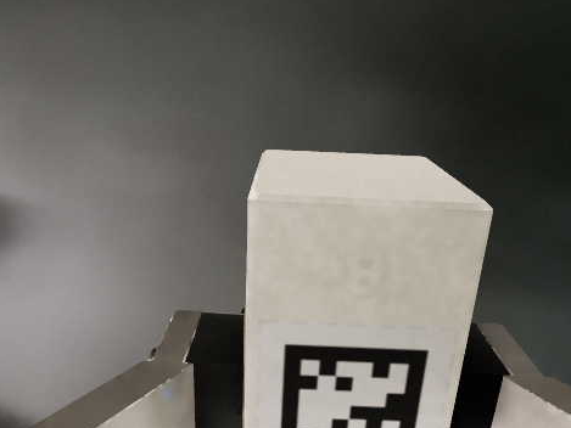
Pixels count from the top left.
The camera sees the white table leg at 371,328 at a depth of 6.0 cm.
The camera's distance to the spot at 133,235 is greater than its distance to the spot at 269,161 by 7.4 cm.
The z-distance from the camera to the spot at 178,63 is 13.0 cm.
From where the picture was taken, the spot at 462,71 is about 12.9 cm away.
